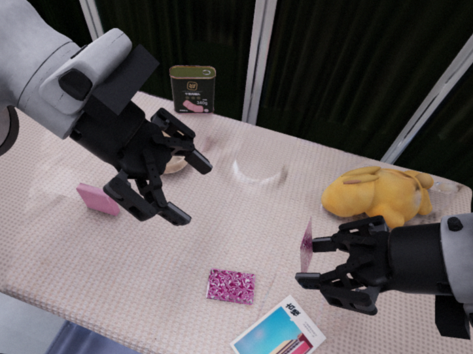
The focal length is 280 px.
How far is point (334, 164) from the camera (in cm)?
71.7
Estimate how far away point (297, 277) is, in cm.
38.3
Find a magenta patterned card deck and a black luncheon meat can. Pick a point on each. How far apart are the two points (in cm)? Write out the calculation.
Magenta patterned card deck: pixel (219, 284), depth ≈ 52.4 cm
Black luncheon meat can: pixel (201, 87), depth ≈ 71.8 cm
Difference in the image plane ≈ 45.6 cm
Depth difference = 71.8 − 52.4 = 19.4 cm
Distance = √(difference in the image plane² + depth difference²) = √(45.6² + 19.4²) = 49.6 cm
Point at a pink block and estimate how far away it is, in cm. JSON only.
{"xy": [90, 194], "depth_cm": 54.8}
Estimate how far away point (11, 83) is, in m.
0.249
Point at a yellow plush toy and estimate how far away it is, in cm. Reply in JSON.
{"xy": [358, 185], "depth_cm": 55.9}
